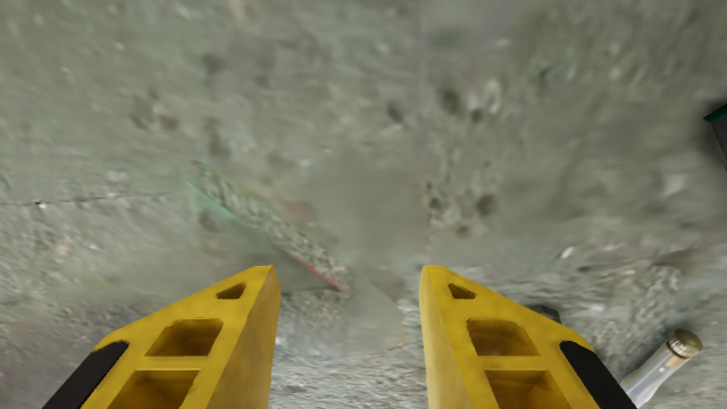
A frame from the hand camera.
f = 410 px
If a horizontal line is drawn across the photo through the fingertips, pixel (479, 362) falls below it.
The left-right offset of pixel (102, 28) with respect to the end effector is 83 mm left.
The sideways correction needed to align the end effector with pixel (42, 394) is 226 mm left.
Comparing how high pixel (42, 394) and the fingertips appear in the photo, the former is lower.
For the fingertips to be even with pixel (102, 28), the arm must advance 77 mm.
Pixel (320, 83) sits 77 mm from the gripper's fingertips.
